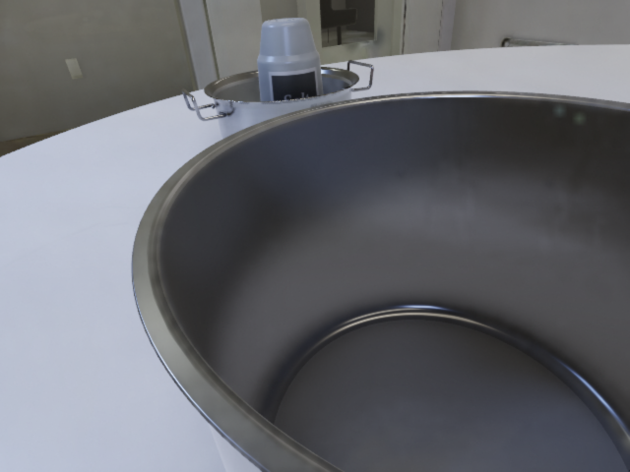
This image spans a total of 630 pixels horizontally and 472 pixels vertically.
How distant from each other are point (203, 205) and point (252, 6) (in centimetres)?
133.2

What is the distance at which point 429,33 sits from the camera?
1560 millimetres

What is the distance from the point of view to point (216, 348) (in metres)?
0.071

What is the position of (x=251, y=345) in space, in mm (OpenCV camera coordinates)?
(-15, 26, 93)

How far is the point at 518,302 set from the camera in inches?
4.39

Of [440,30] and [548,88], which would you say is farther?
[440,30]

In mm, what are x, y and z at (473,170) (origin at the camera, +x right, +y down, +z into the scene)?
(40, -17, 99)

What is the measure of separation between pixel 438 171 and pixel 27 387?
0.426ft

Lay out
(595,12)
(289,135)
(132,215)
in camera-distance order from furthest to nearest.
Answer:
(595,12) > (132,215) > (289,135)

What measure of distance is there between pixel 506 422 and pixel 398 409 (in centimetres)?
2.6

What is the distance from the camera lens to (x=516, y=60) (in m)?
0.458

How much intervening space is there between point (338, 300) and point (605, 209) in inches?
2.78

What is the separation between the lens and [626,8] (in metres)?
1.098

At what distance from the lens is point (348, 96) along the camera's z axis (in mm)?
245

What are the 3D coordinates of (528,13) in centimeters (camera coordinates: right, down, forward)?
(72.5, -75.9, 133.2)

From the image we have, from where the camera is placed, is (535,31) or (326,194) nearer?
(326,194)

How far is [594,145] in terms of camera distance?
0.082 meters

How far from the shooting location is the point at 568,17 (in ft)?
4.037

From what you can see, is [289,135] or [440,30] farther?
[440,30]

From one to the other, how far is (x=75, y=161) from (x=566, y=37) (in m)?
1.503

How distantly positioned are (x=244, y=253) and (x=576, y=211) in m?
0.076

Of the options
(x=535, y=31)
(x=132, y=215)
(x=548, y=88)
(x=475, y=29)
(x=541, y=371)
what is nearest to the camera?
(x=541, y=371)

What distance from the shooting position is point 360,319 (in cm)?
12.5
